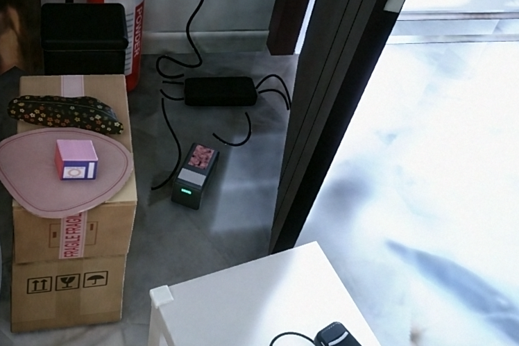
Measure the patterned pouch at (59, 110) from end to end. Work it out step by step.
Physical size ≈ 21.5 cm
Edge pixels: (9, 103), (117, 118)
Size in pixels = √((117 − 9)² + (118 − 103)²) = 109 px
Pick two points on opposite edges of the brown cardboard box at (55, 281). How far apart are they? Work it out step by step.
Physical size ≈ 23.9 cm
Edge pixels: (11, 279), (123, 285)
Size in pixels = √((123 − 11)² + (285 − 279)²) = 112 px
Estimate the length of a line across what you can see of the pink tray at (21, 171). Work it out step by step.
Physical size ≈ 24.0 cm
Edge pixels: (4, 188), (125, 147)
Size in pixels = √((125 − 4)² + (188 − 147)²) = 128 px
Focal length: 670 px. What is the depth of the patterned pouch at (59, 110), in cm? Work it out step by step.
Distance from the camera = focal length × physical size ÷ size in pixels = 670 × 21.5 ÷ 109 = 132.2 cm
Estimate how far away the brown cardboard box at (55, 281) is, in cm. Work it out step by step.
Distance from the camera = focal length × physical size ÷ size in pixels = 670 × 23.9 ÷ 112 = 143.0 cm
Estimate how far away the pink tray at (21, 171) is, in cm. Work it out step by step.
Distance from the camera = focal length × physical size ÷ size in pixels = 670 × 24.0 ÷ 128 = 125.6 cm
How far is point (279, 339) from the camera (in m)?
1.159
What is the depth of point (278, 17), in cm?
214.4
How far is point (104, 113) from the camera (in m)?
1.313
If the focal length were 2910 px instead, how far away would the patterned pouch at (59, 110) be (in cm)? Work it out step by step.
Distance from the camera = focal length × physical size ÷ size in pixels = 2910 × 21.5 ÷ 109 = 574.0 cm
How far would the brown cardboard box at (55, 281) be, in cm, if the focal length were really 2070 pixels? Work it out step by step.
Distance from the camera = focal length × physical size ÷ size in pixels = 2070 × 23.9 ÷ 112 = 441.7 cm
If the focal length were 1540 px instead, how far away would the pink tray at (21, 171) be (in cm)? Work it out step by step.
Distance from the camera = focal length × physical size ÷ size in pixels = 1540 × 24.0 ÷ 128 = 288.8 cm
